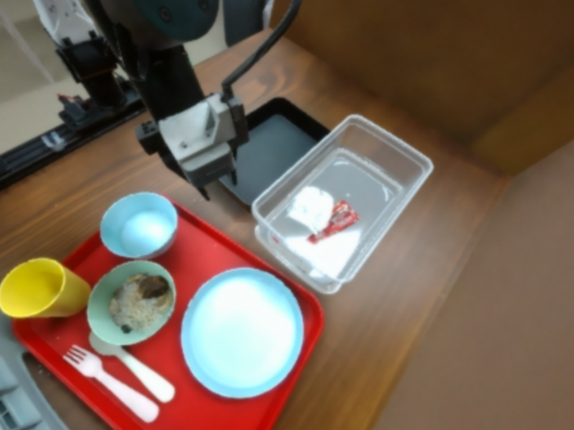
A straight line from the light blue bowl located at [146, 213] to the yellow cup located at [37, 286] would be 19 centimeters long.
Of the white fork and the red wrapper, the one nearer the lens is the white fork.
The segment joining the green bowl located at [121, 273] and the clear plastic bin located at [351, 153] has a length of 50 centimeters.
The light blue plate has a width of 19 centimeters.
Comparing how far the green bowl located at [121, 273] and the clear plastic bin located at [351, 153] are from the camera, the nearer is the green bowl.
